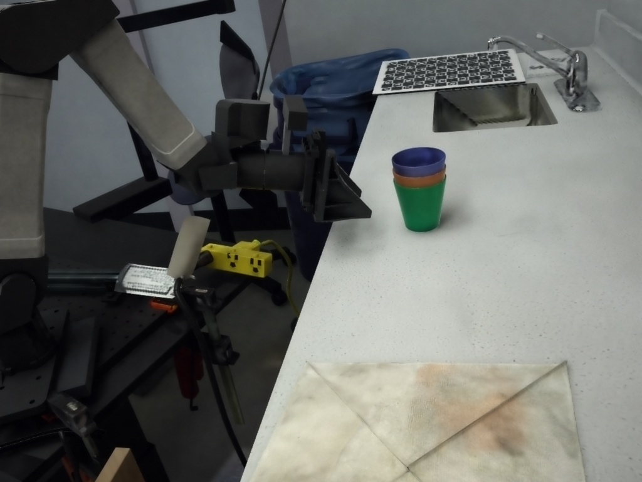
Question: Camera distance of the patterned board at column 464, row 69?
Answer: About 158.2 cm

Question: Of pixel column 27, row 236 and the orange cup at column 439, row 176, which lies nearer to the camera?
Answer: Pixel column 27, row 236

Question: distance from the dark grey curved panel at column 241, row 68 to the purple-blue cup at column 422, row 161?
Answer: About 137.8 cm

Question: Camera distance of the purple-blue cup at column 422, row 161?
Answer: About 84.3 cm

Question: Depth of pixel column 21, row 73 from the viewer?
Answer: About 54.9 cm

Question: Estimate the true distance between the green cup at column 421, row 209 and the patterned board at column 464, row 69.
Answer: About 92.9 cm

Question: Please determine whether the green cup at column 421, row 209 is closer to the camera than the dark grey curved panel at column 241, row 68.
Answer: Yes

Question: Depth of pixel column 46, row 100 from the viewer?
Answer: About 57.3 cm

